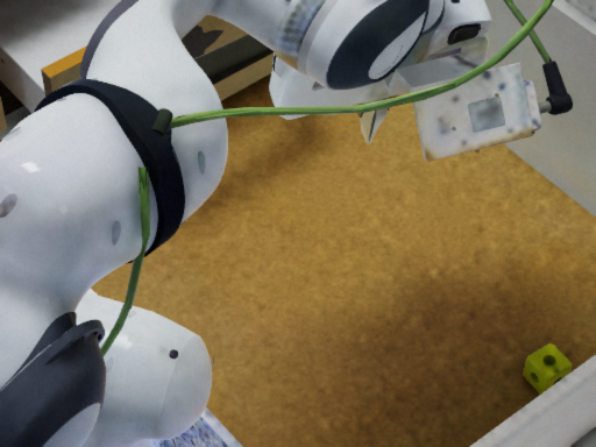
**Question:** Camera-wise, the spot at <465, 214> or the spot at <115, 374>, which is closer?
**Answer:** The spot at <115, 374>

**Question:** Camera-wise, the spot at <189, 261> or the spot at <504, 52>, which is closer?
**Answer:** The spot at <504, 52>

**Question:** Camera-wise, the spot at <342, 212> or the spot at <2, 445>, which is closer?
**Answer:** The spot at <2, 445>

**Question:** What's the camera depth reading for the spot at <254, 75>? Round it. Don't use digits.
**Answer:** One hundred sixty centimetres

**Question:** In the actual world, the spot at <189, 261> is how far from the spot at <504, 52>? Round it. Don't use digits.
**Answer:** Fifty-six centimetres

